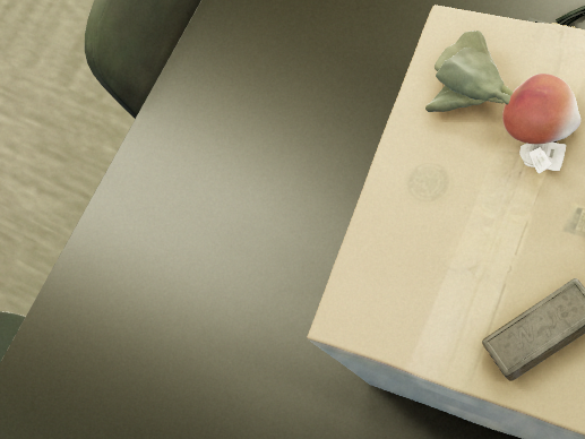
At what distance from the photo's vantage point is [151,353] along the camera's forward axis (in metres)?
1.734

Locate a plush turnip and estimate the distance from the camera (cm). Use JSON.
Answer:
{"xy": [548, 102], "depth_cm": 129.7}

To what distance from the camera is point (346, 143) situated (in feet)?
5.712

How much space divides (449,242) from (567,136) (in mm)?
183

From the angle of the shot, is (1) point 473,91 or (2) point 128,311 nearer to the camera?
(1) point 473,91

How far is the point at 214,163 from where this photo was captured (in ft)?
5.928

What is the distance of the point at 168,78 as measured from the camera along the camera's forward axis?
189.0 cm

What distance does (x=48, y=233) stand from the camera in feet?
9.044

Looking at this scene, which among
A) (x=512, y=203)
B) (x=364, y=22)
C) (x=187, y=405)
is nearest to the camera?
(x=512, y=203)

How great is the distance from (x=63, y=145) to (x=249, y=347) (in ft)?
4.277

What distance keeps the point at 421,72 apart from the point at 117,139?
1.463m

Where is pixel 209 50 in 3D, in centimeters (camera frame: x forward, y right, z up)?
(188.1, -13.6, 27.9)

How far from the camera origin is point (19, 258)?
108.67 inches

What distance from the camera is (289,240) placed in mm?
1720

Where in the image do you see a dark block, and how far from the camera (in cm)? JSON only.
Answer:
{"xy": [543, 330], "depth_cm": 125.4}

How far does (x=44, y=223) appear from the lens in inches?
109.04

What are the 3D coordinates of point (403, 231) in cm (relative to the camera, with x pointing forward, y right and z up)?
(138.0, 13.3, -1.4)

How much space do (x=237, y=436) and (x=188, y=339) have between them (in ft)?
0.554

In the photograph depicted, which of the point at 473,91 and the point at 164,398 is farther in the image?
the point at 164,398
